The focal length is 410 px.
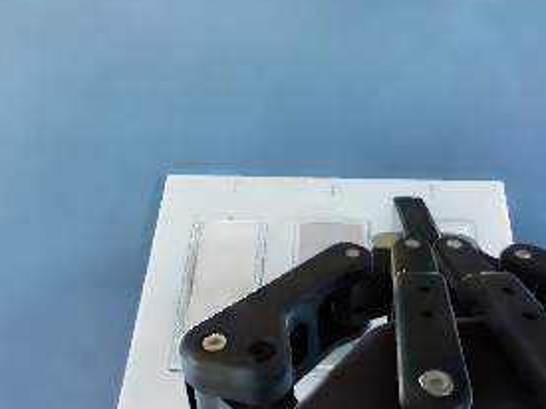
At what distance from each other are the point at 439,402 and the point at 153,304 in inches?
5.47

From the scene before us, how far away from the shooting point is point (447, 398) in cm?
6.3

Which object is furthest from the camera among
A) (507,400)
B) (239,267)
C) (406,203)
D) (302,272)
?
(239,267)

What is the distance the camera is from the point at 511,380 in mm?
72

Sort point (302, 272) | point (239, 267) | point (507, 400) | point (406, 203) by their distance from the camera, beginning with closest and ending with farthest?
point (507, 400) < point (302, 272) < point (406, 203) < point (239, 267)

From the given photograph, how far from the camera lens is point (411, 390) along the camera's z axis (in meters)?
0.066

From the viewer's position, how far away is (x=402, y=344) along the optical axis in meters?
0.076

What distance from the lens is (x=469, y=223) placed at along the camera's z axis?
0.570ft

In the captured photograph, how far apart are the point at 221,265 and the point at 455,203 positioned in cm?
10.8

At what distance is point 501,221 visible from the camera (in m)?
0.173

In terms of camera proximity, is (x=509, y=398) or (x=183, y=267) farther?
(x=183, y=267)

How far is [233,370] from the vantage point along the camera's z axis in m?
0.080

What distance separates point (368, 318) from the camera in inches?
4.63

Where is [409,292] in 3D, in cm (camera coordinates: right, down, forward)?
(3.1, 2.0, 9.0)

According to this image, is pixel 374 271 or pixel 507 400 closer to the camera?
pixel 507 400

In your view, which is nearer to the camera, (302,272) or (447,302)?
(447,302)

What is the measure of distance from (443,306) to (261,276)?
0.338 ft

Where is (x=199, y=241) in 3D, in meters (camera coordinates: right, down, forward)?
(-0.032, 0.017, 0.189)

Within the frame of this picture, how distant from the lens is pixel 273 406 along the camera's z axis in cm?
8.0

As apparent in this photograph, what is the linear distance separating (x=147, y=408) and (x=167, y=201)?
8.8cm

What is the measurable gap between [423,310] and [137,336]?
0.128m

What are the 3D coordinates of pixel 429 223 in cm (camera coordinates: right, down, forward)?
(5.4, 0.7, 13.7)

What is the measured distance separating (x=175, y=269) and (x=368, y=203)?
90 mm
